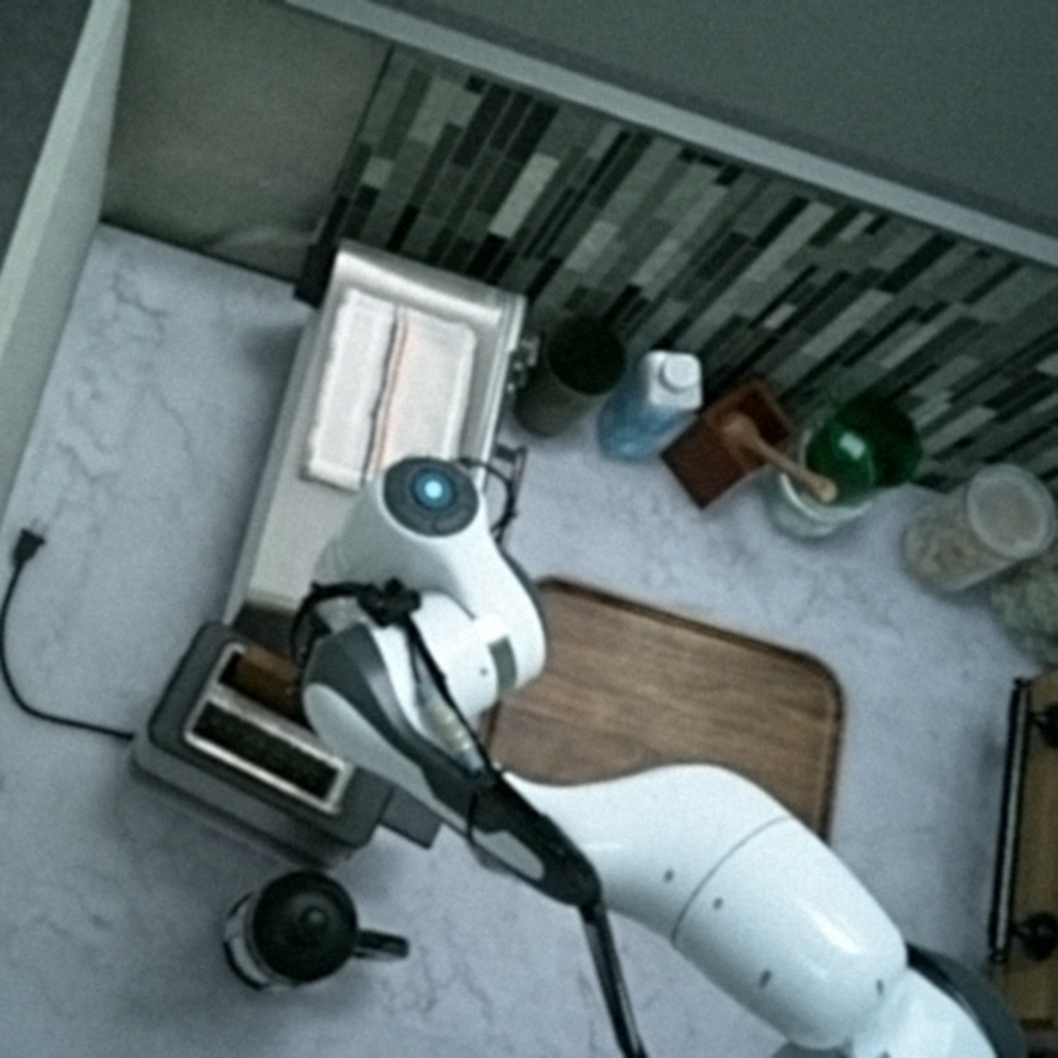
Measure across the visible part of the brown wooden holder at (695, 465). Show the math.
Actual size ≈ 8.7 cm
Edge pixels: (703, 411), (752, 477)
Size in the image = √((752 - 703)² + (477 - 411)²) = 82 px
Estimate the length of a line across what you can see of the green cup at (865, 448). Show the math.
Actual size ≈ 12.0 cm
Edge pixels: (844, 505), (884, 398)
Size in the image = √((884 - 844)² + (505 - 398)²) = 114 px
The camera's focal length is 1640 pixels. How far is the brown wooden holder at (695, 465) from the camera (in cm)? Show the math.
Distance = focal length · actual size / size in the image = 1640 · 8.7 / 82 = 174.0 cm
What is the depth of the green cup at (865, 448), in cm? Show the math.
Distance = focal length · actual size / size in the image = 1640 · 12.0 / 114 = 172.6 cm
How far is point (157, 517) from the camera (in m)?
1.713
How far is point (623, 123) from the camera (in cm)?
142.7
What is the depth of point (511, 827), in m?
1.025
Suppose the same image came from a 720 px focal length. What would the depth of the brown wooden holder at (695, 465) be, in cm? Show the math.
Distance = focal length · actual size / size in the image = 720 · 8.7 / 82 = 76.4 cm
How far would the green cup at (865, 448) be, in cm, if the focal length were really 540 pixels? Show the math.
Distance = focal length · actual size / size in the image = 540 · 12.0 / 114 = 56.8 cm
